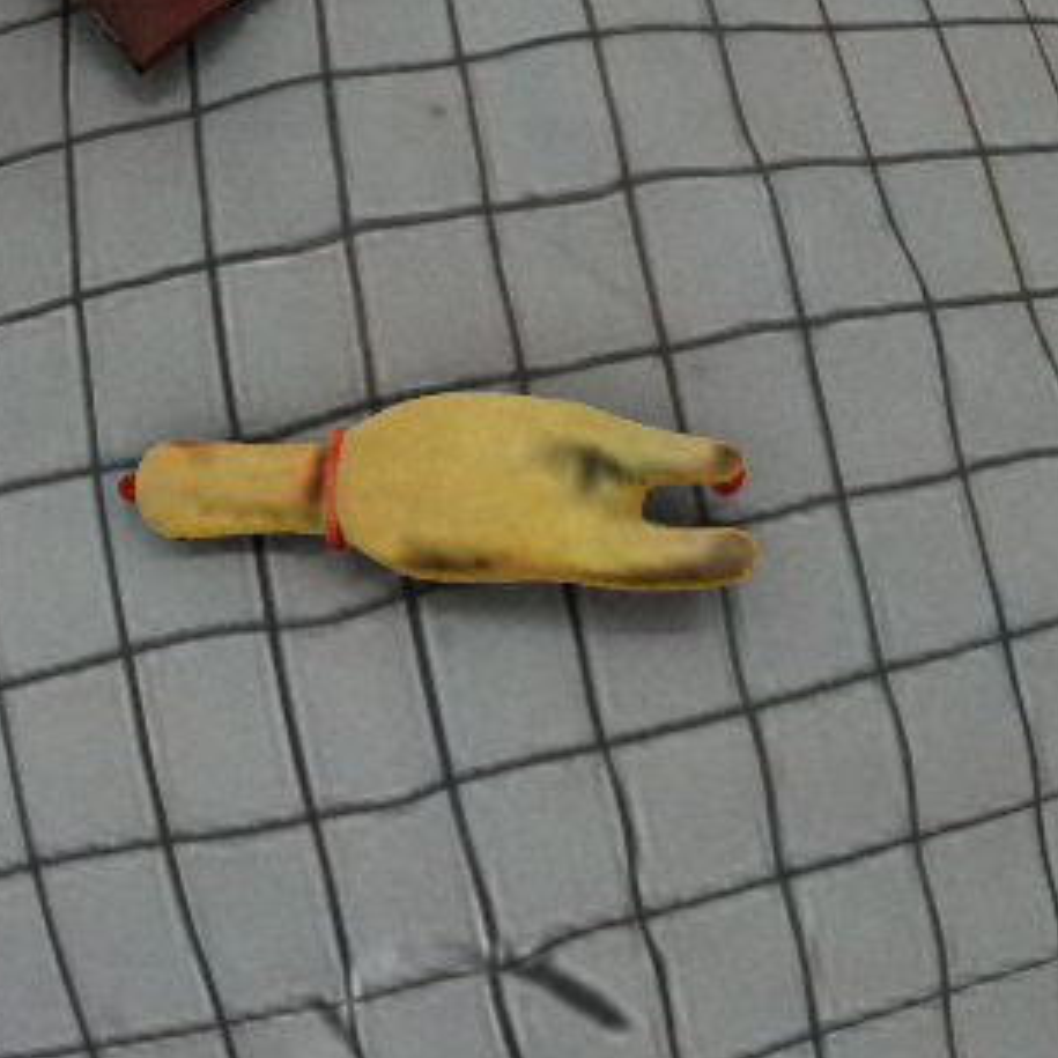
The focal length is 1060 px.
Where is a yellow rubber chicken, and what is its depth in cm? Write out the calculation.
Position in the image: (494, 463)
Edges: (434, 578), (442, 396)
Span in pixels = sqrt((442 - 434)**2 + (578 - 396)**2) = 182 px
Real span ~ 4.0 cm
Distance = focal length * real span / span in pixels = 1060 * 4.0 / 182 = 23.3 cm
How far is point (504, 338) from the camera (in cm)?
26.3
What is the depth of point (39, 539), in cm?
23.7
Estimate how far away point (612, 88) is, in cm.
27.0
